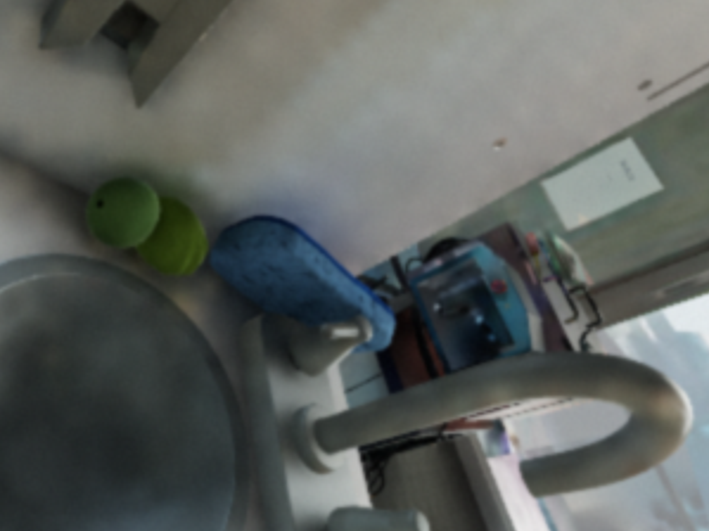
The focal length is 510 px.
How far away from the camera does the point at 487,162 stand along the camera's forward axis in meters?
0.32

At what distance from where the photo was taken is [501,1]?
9.25 inches

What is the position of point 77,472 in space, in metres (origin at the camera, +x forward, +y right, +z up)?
(0.226, -0.140, -0.106)

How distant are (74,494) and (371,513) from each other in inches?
5.71

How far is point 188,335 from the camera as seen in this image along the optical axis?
256 mm

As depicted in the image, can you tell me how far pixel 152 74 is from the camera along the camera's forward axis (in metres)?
0.19

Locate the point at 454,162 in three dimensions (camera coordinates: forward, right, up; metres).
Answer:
(0.309, 0.045, 0.053)

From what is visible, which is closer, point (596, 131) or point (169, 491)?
point (169, 491)

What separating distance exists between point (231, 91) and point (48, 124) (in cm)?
8.3

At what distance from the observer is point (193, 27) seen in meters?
0.18

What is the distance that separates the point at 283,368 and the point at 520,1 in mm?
194

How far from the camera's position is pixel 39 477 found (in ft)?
0.68

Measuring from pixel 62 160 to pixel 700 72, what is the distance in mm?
299

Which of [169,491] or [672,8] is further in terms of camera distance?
[672,8]

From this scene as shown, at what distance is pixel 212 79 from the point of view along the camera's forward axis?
0.713 ft

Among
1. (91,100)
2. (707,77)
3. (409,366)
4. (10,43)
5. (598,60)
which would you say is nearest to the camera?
(10,43)

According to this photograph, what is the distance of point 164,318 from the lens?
251 mm
